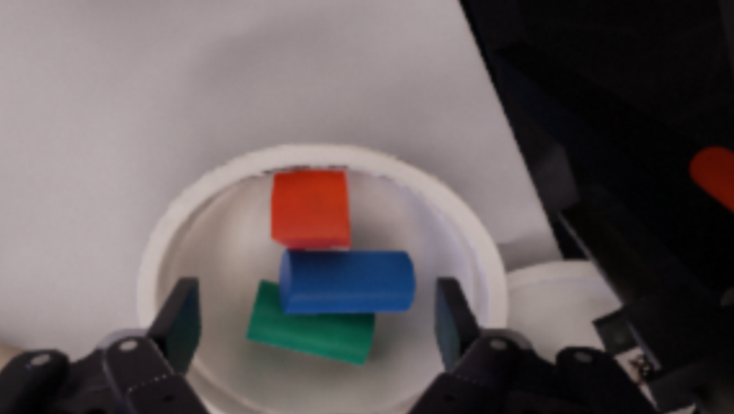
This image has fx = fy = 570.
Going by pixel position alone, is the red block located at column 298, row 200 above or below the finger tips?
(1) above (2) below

(1)

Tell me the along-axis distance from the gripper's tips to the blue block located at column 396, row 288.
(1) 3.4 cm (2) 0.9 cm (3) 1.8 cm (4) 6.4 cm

(4)

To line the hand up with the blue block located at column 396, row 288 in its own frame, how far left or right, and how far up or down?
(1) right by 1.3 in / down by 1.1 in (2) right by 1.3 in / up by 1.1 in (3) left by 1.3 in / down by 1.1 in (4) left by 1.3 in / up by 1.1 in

(1)

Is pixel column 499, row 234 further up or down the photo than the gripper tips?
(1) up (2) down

(1)

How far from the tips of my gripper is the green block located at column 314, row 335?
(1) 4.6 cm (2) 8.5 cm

(2)

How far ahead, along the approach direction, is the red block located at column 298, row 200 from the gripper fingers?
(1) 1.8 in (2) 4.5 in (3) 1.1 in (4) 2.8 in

(3)

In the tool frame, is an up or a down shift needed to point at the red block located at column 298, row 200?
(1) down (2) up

(2)

